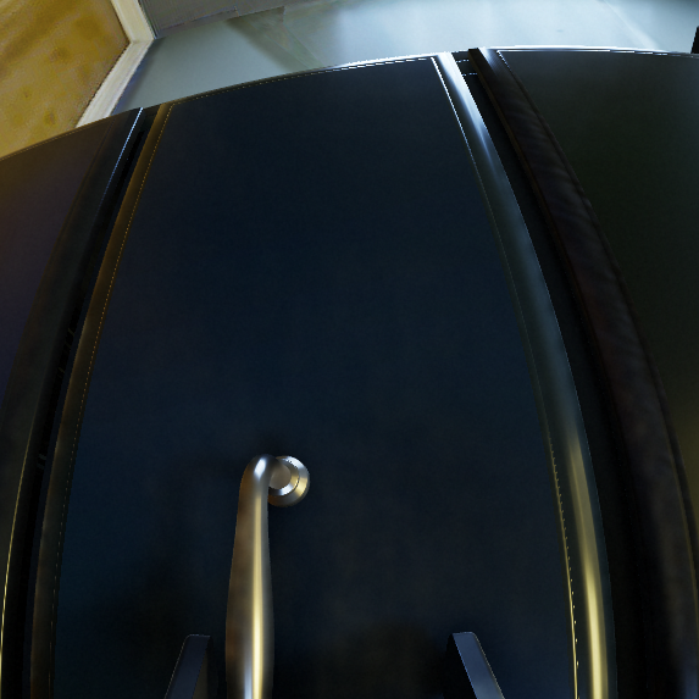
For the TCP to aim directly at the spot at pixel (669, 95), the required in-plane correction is 0.200 m to the right and 0.209 m up.
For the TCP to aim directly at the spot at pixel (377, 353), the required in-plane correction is 0.017 m to the right and 0.073 m up.
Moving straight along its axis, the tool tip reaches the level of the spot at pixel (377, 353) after 0.061 m.
